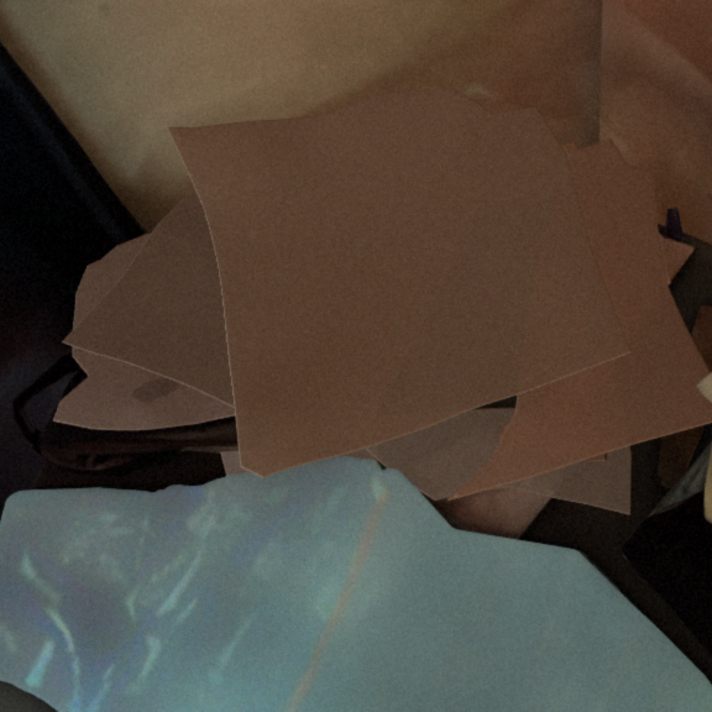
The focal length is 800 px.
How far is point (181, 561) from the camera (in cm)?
57.0
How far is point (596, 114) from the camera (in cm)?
96.9
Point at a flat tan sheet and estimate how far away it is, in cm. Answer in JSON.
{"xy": [126, 388], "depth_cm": 59.9}
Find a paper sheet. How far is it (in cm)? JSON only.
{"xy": [673, 252], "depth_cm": 60.7}
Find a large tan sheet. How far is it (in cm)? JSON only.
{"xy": [471, 300], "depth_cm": 58.7}
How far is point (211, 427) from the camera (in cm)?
57.4
